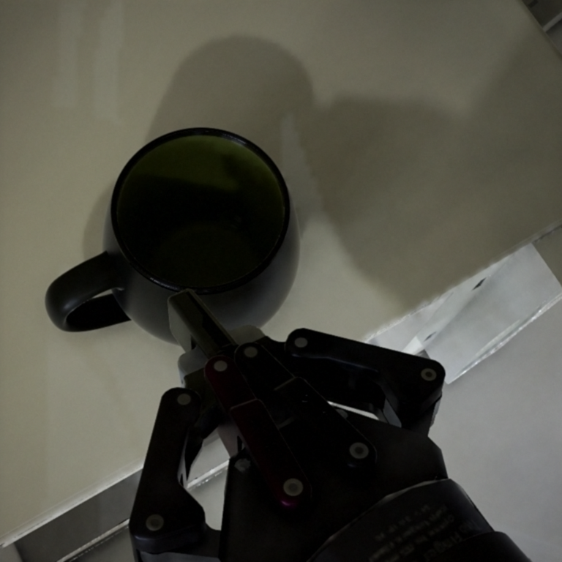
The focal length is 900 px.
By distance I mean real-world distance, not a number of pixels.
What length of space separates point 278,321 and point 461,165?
0.515 ft

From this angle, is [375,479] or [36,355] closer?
[375,479]

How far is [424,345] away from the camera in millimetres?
816

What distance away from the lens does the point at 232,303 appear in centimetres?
43.3

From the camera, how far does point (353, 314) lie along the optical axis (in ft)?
1.771

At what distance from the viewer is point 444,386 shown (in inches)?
33.40

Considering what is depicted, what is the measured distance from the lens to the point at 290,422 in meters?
0.312

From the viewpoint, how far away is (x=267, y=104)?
1.900ft

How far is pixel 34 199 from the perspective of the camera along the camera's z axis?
0.547m

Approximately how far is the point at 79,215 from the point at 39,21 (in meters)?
0.138

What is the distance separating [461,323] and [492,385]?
0.148 metres

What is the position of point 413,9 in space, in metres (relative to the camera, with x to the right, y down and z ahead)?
(0.090, -0.183, 0.610)

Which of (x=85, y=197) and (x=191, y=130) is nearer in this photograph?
(x=191, y=130)

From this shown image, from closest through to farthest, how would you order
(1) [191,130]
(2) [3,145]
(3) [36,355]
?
1. (1) [191,130]
2. (3) [36,355]
3. (2) [3,145]

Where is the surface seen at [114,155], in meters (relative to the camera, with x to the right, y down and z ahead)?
(-0.103, -0.078, 0.560)

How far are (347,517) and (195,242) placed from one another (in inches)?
11.00

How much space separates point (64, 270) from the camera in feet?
1.755
